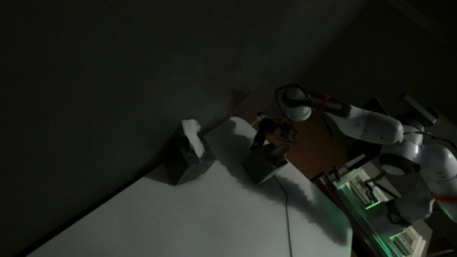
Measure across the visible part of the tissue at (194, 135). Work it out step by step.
True size ≈ 12.3 cm
Opposite edges: (189, 119), (200, 155)
Size in pixels = √((200 - 189)² + (155 - 119)²) = 38 px
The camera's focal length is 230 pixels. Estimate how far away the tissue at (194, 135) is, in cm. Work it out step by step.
Depth = focal length · true size / size in pixels = 230 · 12.3 / 38 = 74.4 cm
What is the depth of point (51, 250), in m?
0.50
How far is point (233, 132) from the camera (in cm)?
110.4
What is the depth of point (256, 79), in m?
1.04
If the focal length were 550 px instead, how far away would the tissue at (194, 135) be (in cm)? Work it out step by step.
Depth = focal length · true size / size in pixels = 550 · 12.3 / 38 = 178.0 cm
